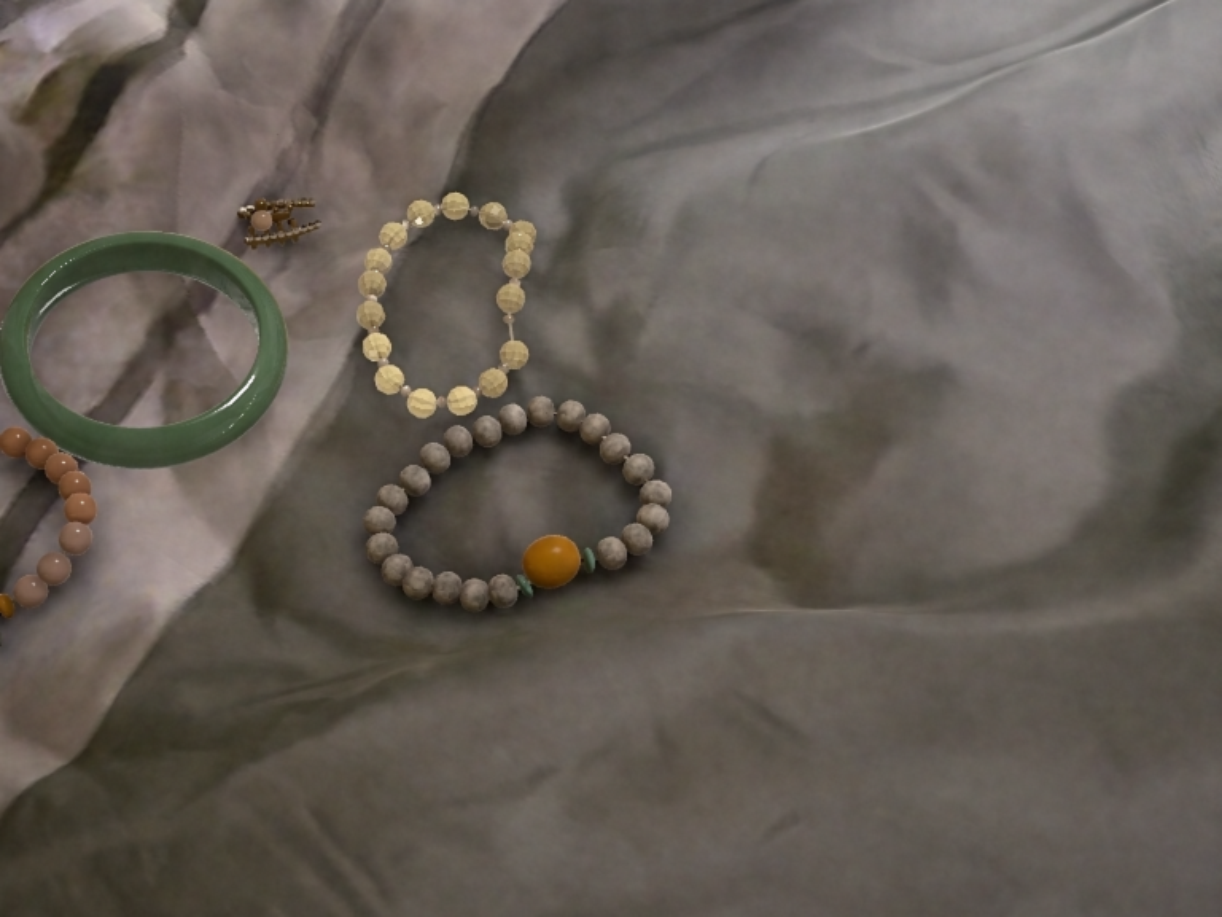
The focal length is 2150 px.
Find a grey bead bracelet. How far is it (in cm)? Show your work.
Pixel: (549, 570)
Edge pixels: (367, 554), (649, 457)
Span in pixels = √((649 - 367)² + (554 - 457)²) = 298 px
True span ≈ 7.5 cm
Depth = focal length · true span / span in pixels = 2150 · 7.5 / 298 = 54.1 cm
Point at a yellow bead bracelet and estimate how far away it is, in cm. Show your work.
Pixel: (489, 214)
Edge pixels: (366, 300), (517, 310)
Span in pixels = √((517 - 366)² + (310 - 300)²) = 151 px
True span ≈ 4.1 cm
Depth = focal length · true span / span in pixels = 2150 · 4.1 / 151 = 58.4 cm
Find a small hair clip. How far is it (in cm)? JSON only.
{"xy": [258, 209], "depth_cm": 60.9}
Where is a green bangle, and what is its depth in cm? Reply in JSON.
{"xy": [196, 261], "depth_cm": 58.5}
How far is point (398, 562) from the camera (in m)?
0.533
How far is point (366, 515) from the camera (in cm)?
54.3
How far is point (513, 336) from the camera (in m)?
0.576
